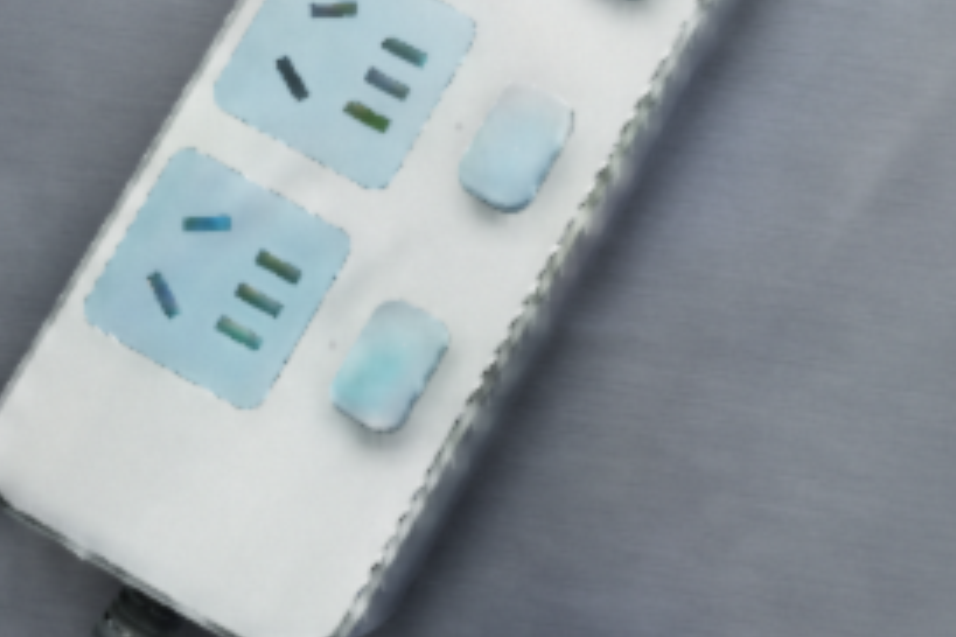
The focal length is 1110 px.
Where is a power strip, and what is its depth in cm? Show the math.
Position in the image: (292, 467)
Edge pixels: (189, 84), (566, 310)
Size in the image = √((566 - 189)² + (310 - 84)²) = 440 px
Actual size ≈ 7.4 cm
Distance = focal length × actual size / size in the image = 1110 × 7.4 / 440 = 18.7 cm
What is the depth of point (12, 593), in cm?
21.2
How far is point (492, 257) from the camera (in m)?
0.182
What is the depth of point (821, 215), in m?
0.215
